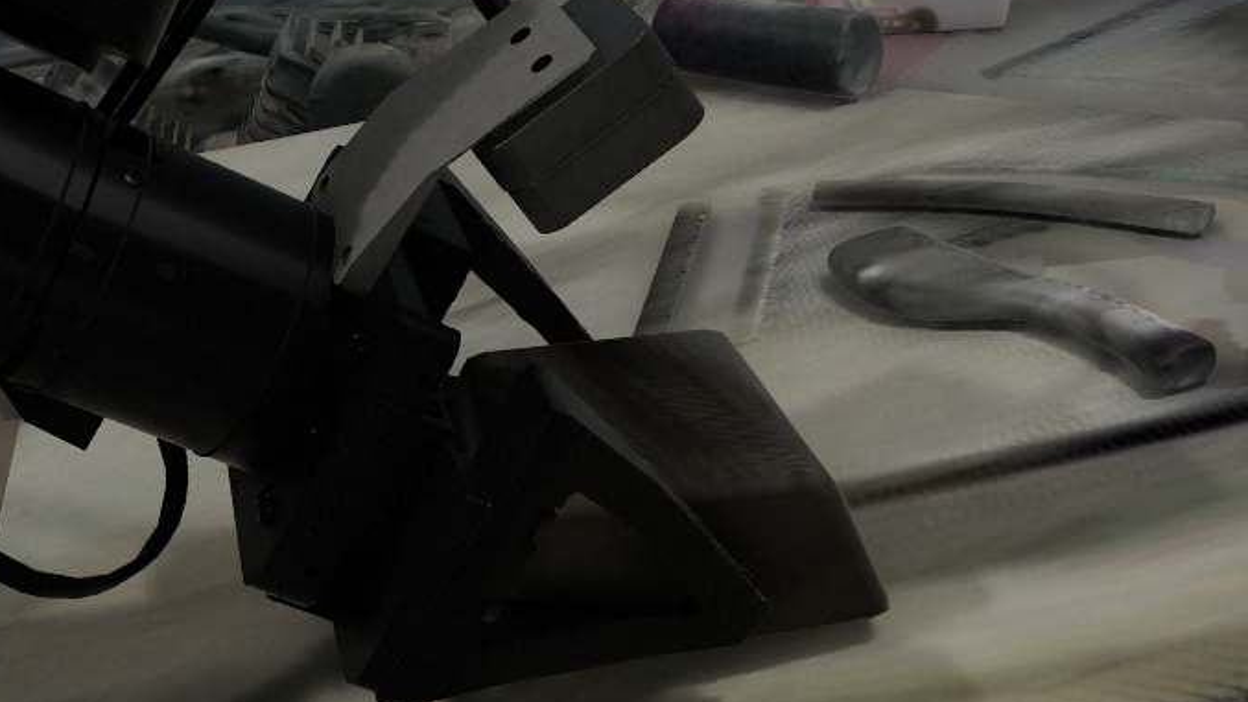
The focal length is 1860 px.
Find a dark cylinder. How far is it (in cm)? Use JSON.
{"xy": [758, 50], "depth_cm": 71.8}
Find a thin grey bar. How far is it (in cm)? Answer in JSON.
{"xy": [948, 190], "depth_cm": 60.7}
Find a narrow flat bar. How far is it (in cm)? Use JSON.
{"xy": [688, 223], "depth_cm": 61.6}
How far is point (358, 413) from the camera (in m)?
0.35
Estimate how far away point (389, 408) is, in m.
0.35
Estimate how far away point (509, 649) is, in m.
0.36
